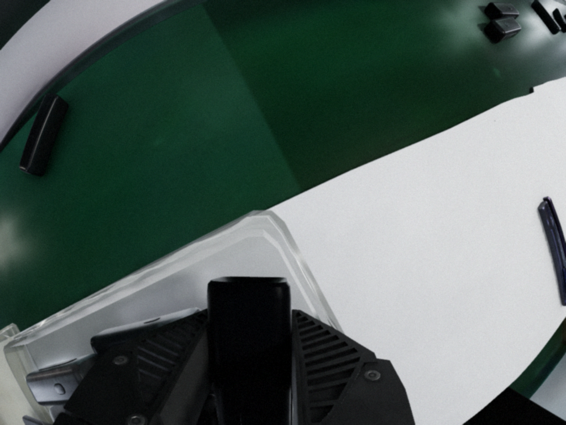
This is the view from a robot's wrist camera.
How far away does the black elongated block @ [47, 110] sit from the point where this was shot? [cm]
~18.4cm
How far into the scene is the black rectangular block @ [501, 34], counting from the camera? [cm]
~20.6cm
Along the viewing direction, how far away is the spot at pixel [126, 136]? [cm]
~21.3cm
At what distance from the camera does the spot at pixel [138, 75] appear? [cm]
~21.9cm
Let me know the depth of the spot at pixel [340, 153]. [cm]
~21.2cm
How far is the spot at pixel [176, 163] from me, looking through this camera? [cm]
~21.0cm
